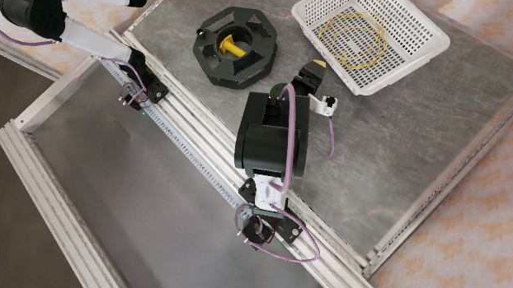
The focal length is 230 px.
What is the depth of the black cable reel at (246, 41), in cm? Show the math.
Actual size ≈ 25.7 cm
Edges: (202, 68), (272, 26)
Size in pixels = √((272 − 202)² + (68 − 26)²) = 82 px
Distance from the camera = focal length × actual size / size in pixels = 230 × 25.7 / 82 = 72.1 cm
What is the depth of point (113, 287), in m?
0.683
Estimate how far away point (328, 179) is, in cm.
64.5
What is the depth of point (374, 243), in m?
0.589
